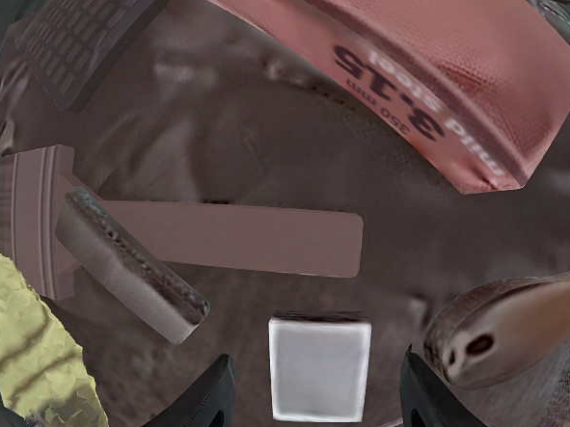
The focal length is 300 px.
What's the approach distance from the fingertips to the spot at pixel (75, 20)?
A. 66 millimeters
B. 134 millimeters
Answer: A
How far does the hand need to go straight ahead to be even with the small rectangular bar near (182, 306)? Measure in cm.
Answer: 0.7 centimeters
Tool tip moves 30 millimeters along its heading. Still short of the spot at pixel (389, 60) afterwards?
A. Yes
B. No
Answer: B
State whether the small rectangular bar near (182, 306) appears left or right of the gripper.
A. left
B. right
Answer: A
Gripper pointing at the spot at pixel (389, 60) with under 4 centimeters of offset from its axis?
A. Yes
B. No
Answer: B
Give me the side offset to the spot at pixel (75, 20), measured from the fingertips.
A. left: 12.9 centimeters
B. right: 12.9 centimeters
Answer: A
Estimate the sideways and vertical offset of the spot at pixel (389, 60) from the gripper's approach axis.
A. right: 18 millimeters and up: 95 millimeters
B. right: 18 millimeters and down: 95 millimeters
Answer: A
